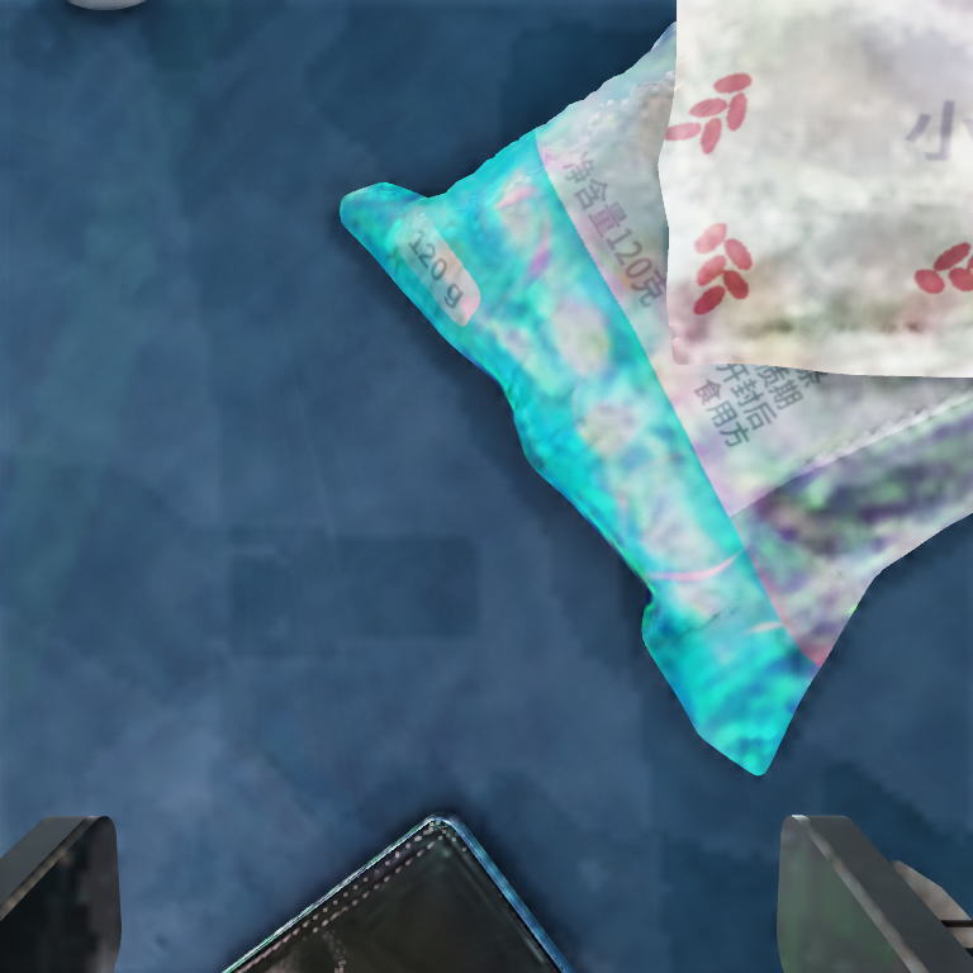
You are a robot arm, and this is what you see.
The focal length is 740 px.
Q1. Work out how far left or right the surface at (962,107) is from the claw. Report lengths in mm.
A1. 82 mm right.

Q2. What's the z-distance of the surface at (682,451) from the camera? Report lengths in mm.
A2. 159 mm.

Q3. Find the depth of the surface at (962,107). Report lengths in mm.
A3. 120 mm.

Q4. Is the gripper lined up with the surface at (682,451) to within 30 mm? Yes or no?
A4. No.

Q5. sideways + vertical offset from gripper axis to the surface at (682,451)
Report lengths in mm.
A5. 47 mm right and 51 mm up.

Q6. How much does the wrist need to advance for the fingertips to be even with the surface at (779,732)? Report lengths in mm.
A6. 61 mm.

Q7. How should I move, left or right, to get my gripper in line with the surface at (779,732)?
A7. Right.

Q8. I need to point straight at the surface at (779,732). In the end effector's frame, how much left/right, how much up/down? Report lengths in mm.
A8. 69 mm right and 10 mm down.

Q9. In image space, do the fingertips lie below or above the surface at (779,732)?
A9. Below.

